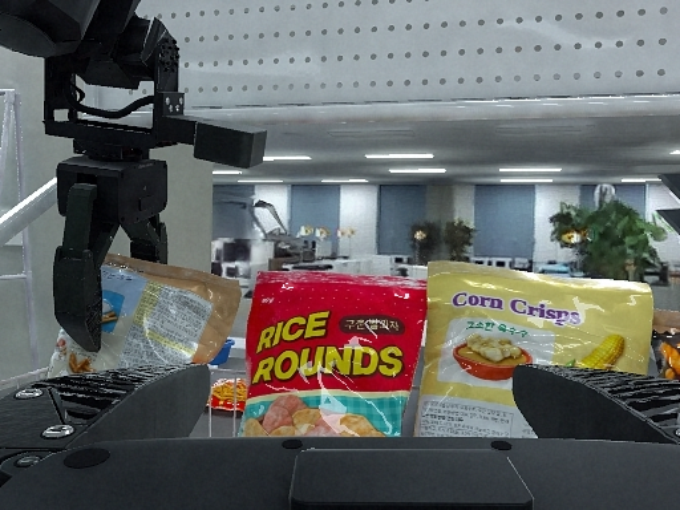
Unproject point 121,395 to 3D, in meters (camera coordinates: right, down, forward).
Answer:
(-0.046, 0.029, 0.123)

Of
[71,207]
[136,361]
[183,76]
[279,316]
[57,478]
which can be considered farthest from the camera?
[183,76]

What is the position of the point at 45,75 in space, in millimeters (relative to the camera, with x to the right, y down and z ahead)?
(-231, -142, 461)

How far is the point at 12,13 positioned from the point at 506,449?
1.263 ft

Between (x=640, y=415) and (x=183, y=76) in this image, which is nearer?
(x=640, y=415)

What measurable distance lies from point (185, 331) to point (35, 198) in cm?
19.0

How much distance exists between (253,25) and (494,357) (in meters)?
0.39

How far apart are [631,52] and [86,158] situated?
1.504 feet

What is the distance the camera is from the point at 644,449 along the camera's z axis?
0.07 meters

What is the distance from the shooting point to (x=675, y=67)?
1.585ft

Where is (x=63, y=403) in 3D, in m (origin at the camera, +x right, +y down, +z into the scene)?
(-0.057, 0.030, 0.120)

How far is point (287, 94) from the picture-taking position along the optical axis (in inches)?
22.34

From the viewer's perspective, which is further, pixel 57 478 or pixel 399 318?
pixel 399 318

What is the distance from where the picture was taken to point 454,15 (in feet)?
1.73

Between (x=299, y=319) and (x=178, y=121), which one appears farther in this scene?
(x=299, y=319)

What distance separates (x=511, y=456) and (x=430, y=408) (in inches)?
16.87

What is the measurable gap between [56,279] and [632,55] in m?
0.50

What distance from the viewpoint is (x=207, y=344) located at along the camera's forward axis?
523 mm

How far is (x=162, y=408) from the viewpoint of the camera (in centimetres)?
13.9

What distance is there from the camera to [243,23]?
577 millimetres

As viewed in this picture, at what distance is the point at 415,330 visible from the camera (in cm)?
50.0

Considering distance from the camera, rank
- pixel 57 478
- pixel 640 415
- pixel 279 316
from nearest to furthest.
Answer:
pixel 57 478 < pixel 640 415 < pixel 279 316

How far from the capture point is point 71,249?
1.474ft
